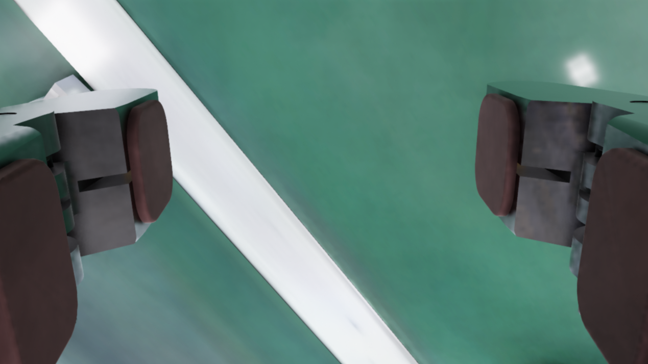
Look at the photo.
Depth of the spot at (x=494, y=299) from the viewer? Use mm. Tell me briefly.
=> The camera sees the spot at (x=494, y=299) at a depth of 278mm.
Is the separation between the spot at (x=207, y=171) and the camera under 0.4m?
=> Yep
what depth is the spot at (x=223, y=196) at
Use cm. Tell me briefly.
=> The spot at (x=223, y=196) has a depth from the camera of 28.2cm.
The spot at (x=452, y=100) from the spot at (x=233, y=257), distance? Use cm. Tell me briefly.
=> The Euclidean distance from the spot at (x=452, y=100) to the spot at (x=233, y=257) measures 17.0cm.
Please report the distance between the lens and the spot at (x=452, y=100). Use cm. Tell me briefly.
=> From the lens, the spot at (x=452, y=100) is about 22.5cm away.
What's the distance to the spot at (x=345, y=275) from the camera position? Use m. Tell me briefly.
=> The estimated depth of the spot at (x=345, y=275) from the camera is 0.293m.
